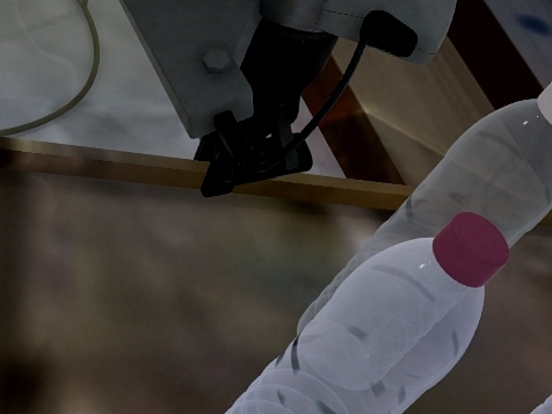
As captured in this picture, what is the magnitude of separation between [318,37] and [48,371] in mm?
229

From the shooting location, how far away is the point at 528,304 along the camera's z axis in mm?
962

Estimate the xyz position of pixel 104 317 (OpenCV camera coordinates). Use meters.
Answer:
(-0.096, 0.062, 0.731)

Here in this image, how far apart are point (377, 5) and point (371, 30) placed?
1.7 cm

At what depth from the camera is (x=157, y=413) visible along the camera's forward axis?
0.705 meters

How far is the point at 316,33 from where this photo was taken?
0.707m

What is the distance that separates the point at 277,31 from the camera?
70.2 cm

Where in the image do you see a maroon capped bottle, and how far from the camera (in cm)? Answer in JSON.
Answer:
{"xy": [378, 307], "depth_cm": 56.7}

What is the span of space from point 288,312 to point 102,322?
0.136 meters

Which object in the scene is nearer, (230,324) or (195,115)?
(195,115)

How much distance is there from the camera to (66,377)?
0.689 m

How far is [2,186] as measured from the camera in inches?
29.79

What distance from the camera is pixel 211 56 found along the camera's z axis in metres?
0.651

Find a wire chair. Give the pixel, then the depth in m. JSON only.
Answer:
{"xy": [82, 1], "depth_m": 2.056}

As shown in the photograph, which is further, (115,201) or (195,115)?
(115,201)

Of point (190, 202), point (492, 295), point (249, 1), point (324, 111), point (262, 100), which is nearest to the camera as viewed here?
point (324, 111)

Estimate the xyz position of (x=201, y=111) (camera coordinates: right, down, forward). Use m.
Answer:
(-0.037, -0.047, 0.641)

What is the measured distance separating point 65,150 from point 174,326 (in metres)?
0.125

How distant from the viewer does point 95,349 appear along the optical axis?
0.712m
